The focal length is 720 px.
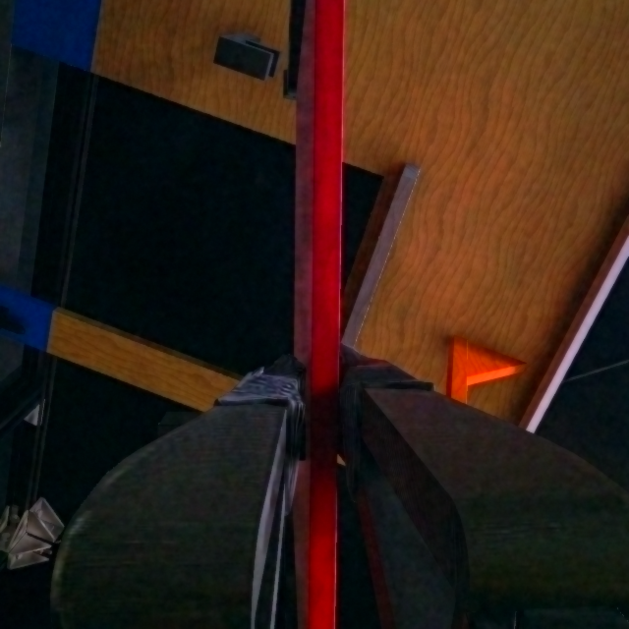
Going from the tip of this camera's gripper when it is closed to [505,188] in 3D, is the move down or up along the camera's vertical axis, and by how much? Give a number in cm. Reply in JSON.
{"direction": "up", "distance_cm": 7.5}

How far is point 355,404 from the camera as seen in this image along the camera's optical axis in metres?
0.121

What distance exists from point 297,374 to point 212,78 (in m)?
0.280

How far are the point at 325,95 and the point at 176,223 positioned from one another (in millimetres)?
416

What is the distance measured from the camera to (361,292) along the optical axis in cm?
37.0

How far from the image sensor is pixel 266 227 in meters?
0.513

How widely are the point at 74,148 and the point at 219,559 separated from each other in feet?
1.547

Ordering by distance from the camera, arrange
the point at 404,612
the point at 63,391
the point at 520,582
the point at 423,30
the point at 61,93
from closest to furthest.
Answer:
the point at 520,582, the point at 404,612, the point at 423,30, the point at 61,93, the point at 63,391

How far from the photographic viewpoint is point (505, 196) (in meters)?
0.367

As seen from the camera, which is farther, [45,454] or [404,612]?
[45,454]

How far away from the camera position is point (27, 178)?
453mm

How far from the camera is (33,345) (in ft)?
1.512

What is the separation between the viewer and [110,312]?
22.44 inches

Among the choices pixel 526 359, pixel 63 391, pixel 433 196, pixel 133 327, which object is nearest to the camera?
pixel 433 196

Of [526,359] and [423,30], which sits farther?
[526,359]

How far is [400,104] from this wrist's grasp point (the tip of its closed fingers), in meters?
0.244

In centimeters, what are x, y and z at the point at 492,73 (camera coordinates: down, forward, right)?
(-11.6, 34.5, 8.5)

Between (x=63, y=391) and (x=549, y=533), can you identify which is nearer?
(x=549, y=533)

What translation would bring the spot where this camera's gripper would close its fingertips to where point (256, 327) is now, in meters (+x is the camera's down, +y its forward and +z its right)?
(-0.001, 0.400, -0.045)

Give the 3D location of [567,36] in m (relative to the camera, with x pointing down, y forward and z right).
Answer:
(-0.128, 0.333, 0.117)

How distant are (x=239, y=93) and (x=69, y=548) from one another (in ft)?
1.092

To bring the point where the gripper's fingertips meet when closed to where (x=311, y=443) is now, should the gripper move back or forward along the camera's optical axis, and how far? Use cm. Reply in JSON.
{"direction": "back", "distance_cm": 1.8}

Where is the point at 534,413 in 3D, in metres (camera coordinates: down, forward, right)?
(0.054, 0.397, 0.121)

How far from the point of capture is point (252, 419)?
0.108m

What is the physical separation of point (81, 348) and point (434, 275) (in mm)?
226

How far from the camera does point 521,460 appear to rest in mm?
85
